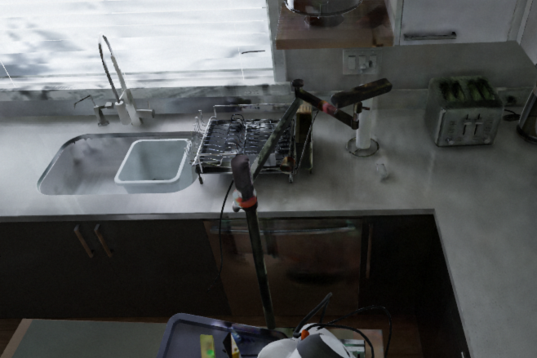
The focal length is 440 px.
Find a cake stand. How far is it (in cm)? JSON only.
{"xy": [333, 19], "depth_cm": 163.9}
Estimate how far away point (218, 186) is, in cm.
177.0
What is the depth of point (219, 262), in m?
1.88
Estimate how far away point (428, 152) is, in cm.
188.0
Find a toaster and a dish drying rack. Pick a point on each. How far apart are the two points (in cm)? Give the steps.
Toaster: pixel (477, 100), depth ≈ 180.0 cm
Dish drying rack: pixel (228, 145), depth ≈ 187.0 cm
Difference across the image ≈ 103.3 cm
Depth difference = 187.0 − 180.0 = 7.0 cm
Total distance = √(difference across the image² + depth difference²) = √(103.3² + 7.0²) = 103.5 cm
